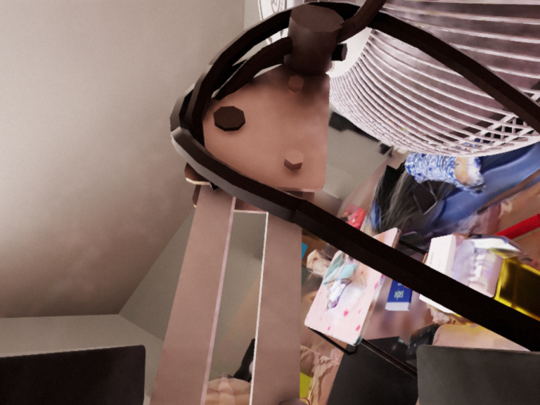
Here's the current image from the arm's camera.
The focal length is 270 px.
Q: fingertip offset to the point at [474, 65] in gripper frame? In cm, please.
right 6.2 cm / up 8.6 cm / forward 1.4 cm

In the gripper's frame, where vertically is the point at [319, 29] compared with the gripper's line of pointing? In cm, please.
up 9.6 cm

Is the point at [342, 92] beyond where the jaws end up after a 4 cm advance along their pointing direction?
yes

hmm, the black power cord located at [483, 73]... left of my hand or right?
right

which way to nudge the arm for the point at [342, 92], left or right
right

